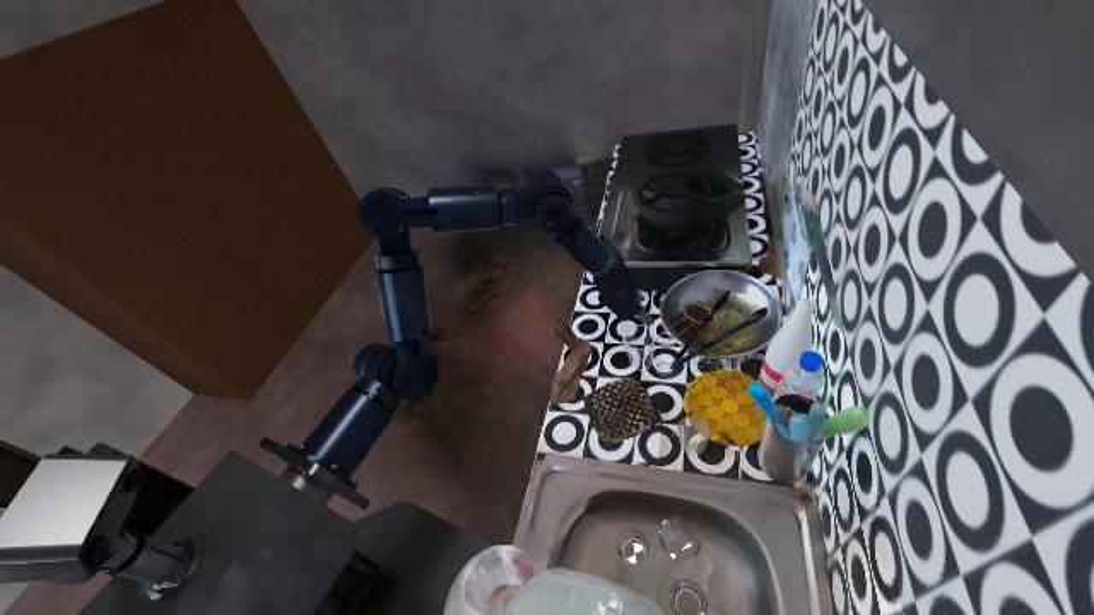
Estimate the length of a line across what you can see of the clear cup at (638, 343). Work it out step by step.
Physical size ≈ 10.0 cm
Edge pixels: (638, 324), (638, 368)
Apparent size = 368 − 324 = 44 px
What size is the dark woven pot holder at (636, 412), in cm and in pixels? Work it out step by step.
Physical size ≈ 14.0 cm
Edge pixels: (591, 424), (649, 395)
Apparent size = √((649 − 591)² + (424 − 395)²) = 65 px
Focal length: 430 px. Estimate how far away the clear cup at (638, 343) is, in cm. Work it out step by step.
Depth = focal length × physical size / apparent size = 430 × 10.0 / 44 = 97.7 cm
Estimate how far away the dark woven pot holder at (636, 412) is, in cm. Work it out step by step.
Depth = focal length × physical size / apparent size = 430 × 14.0 / 65 = 92.6 cm
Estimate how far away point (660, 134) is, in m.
1.52
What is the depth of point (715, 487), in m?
0.79
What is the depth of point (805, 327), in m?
0.72
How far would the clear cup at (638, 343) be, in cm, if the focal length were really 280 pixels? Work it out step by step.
Depth = focal length × physical size / apparent size = 280 × 10.0 / 44 = 63.6 cm
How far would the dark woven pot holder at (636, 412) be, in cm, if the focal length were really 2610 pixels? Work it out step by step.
Depth = focal length × physical size / apparent size = 2610 × 14.0 / 65 = 562.2 cm
